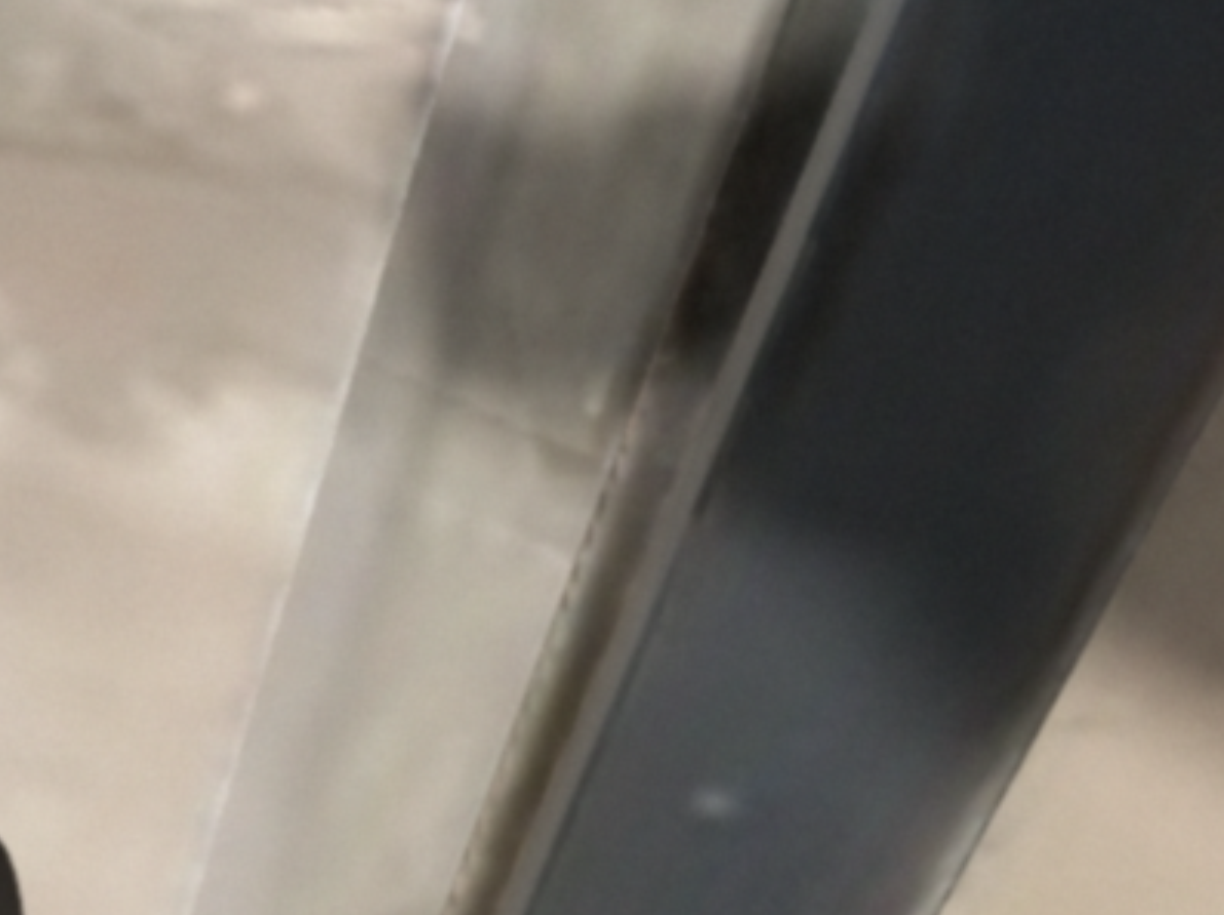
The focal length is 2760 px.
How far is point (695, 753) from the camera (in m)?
0.228
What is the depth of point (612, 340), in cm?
23.5
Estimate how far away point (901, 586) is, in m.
0.216
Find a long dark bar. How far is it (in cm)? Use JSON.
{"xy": [966, 281], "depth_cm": 20.0}
